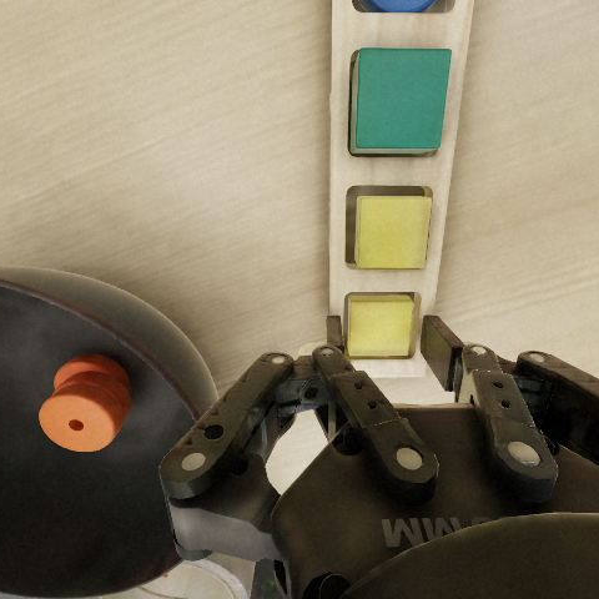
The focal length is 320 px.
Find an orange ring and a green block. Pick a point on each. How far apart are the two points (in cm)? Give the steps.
Orange ring: pixel (102, 362), depth ≈ 17.7 cm
Green block: pixel (403, 122), depth ≈ 12.3 cm
Gap in the image plane ≈ 18.5 cm
Depth gap = 17.7 - 12.3 = 5.4 cm
Distance = √(gap in the image plane² + depth gap²) = √(18.5² + 5.4²) = 19.3 cm
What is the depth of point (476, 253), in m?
0.17
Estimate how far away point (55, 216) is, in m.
0.16
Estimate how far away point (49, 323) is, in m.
0.18
